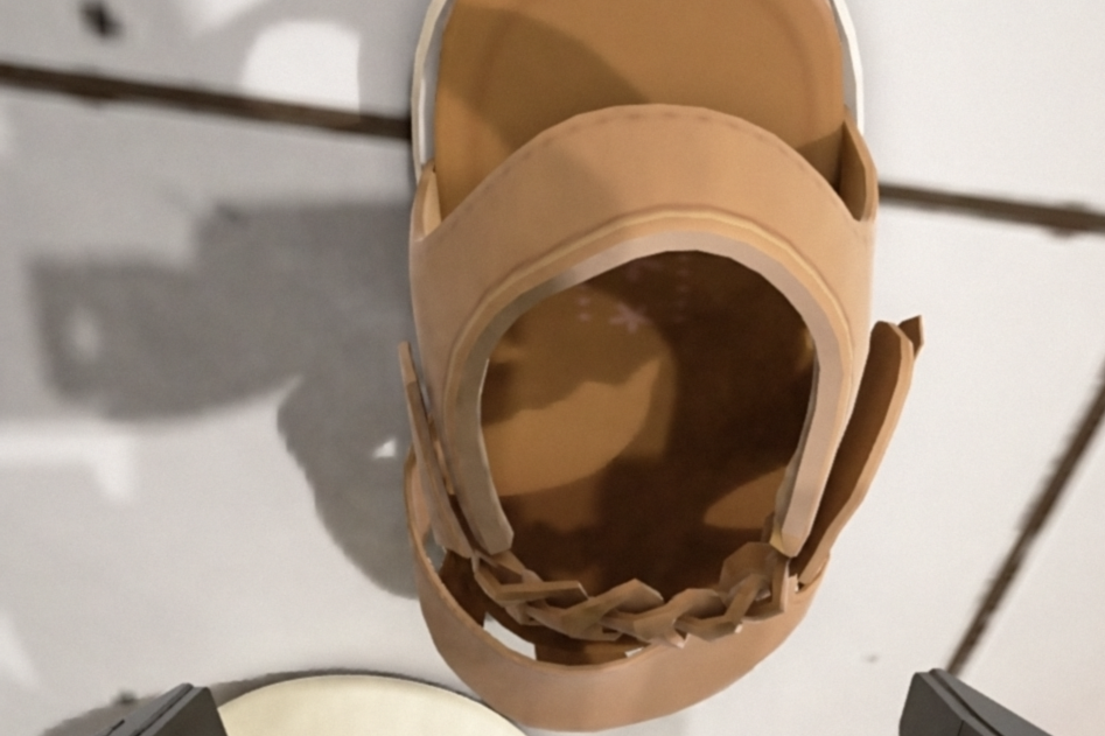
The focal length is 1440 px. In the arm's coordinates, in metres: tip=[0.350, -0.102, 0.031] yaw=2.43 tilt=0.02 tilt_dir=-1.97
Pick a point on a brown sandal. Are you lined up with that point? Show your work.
Brown sandal: at (673, 152)
Going straight down, the gripper lands at: (565, 240)
Gap right in the picture ≈ 0.012 m
Gap up in the picture ≈ 0.040 m
Picture right, in the arm's axes = (cos(yaw), sin(yaw)) = (cos(2.43), sin(2.43)) = (-0.757, 0.653)
Picture up, in the arm's axes = (-sin(yaw), cos(yaw)) = (-0.653, -0.757)
Move = gap right × picture right + gap up × picture up = 0.012 × (-0.757, 0.653) + 0.040 × (-0.653, -0.757) = (-0.035, -0.022) m
Goal = tip + move = (0.350, -0.102) + (-0.035, -0.022) = (0.315, -0.124) m
Length of the move = √((-0.035)² + (-0.022)²) = 0.041 m
Lined up (within 0.02 m)? 0.041 ≥ 0.02, so no
